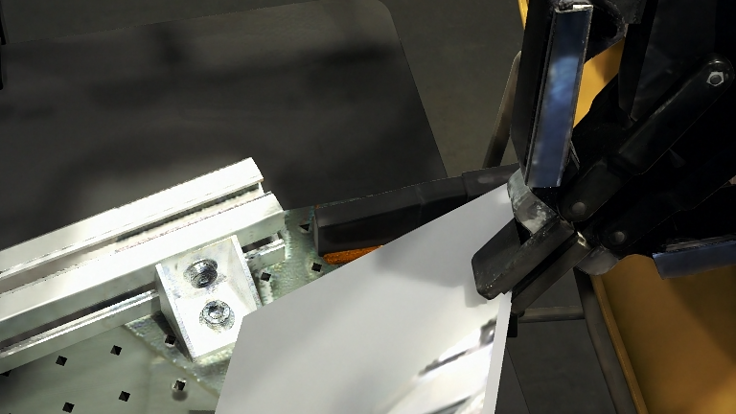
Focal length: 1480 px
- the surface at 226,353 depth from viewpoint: 68.9 centimeters
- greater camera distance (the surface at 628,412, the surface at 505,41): the surface at 505,41
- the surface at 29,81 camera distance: 80.0 centimeters
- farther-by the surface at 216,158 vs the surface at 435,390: 31.1 centimeters
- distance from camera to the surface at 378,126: 78.9 centimeters
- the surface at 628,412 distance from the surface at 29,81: 38.4 centimeters
